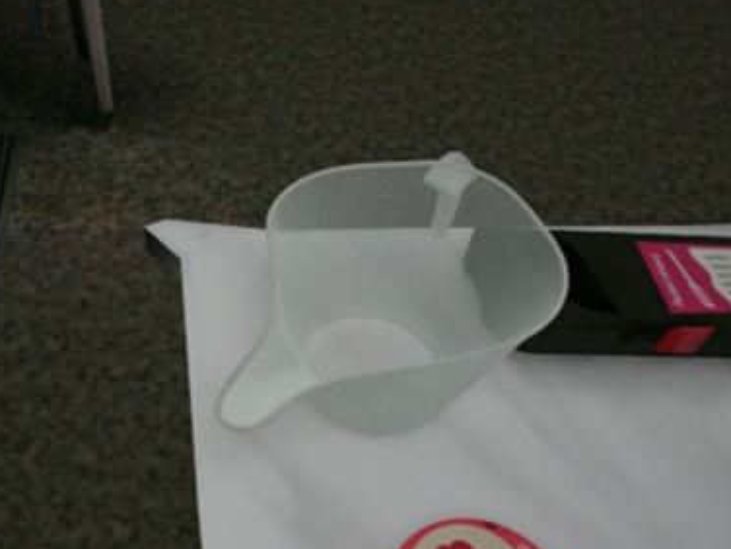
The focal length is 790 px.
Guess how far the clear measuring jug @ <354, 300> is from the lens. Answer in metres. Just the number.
0.59
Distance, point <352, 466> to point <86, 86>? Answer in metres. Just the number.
1.82
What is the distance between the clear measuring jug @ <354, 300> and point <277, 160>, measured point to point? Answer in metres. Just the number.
1.43
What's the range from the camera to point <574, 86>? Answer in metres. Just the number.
2.38
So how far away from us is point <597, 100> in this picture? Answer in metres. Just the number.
2.35
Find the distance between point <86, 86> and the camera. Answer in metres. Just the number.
2.06
